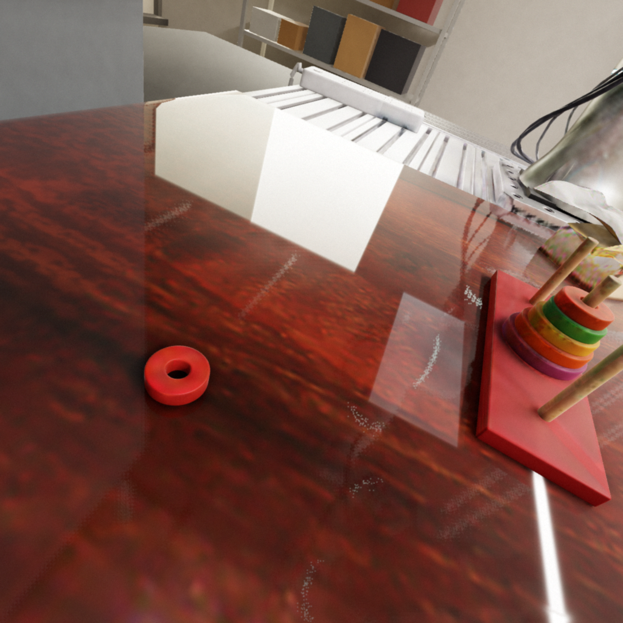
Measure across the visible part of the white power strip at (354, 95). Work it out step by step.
Actual span ≈ 23.8 cm
Edges: (301, 74), (422, 123)
Apparent span = √((422 − 301)² + (123 − 74)²) = 131 px
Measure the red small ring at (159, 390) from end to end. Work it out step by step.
Actual span ≈ 2.6 cm
Edges: (177, 345), (177, 405)
Apparent span = 405 − 345 = 60 px
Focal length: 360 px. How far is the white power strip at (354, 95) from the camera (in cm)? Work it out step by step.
Distance from the camera = focal length × actual span / apparent span = 360 × 23.8 / 131 = 65.4 cm
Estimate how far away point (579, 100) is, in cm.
45.5
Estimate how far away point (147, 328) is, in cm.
16.5
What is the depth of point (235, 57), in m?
1.002
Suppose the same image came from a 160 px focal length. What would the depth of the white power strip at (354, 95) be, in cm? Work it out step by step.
Distance from the camera = focal length × actual span / apparent span = 160 × 23.8 / 131 = 29.1 cm
